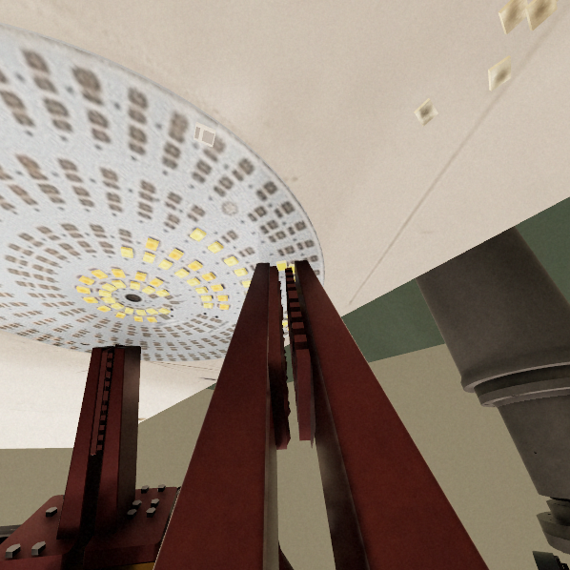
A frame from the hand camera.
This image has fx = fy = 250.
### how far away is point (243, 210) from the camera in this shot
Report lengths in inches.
2.5

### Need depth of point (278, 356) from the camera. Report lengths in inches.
1.5

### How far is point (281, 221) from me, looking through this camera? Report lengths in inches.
2.7

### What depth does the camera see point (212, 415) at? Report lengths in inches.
1.1

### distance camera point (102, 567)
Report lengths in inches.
3.3

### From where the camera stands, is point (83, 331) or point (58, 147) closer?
point (58, 147)

